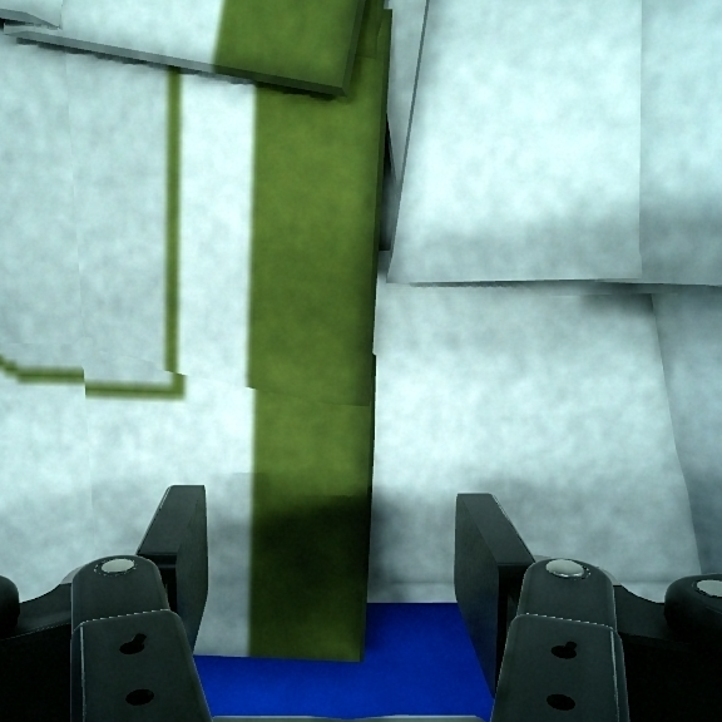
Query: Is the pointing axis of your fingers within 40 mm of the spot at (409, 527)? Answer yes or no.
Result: Yes.
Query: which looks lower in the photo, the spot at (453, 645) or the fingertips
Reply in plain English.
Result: In the photo, the spot at (453, 645) appears lower than the fingertips.
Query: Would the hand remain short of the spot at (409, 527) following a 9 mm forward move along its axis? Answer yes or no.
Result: Yes.
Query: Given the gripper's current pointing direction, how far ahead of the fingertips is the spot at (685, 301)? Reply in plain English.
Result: Roughly 5 mm.
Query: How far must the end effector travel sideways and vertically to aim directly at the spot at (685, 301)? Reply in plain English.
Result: Shift 70 mm to the right and 48 mm up.
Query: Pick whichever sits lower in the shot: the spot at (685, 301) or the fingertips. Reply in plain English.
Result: In the shot, the fingertips appear lower than the spot at (685, 301).
